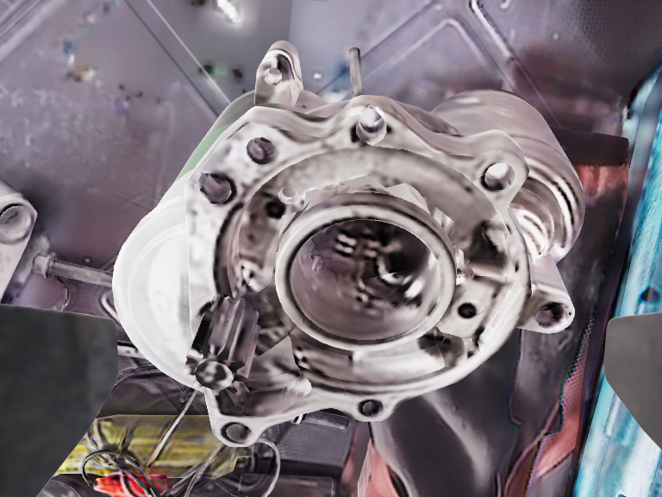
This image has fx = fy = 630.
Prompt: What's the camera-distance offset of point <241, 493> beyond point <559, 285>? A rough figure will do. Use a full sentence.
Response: The depth gap between point <559, 285> and the farther point <241, 493> is 13 centimeters.

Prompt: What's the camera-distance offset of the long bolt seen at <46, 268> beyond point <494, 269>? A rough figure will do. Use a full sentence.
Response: The depth gap between point <494, 269> and the farther long bolt seen at <46, 268> is 12 centimeters.

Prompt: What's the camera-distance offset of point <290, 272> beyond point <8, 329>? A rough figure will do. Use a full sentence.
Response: The depth gap between point <8, 329> and the farther point <290, 272> is 8 centimeters.

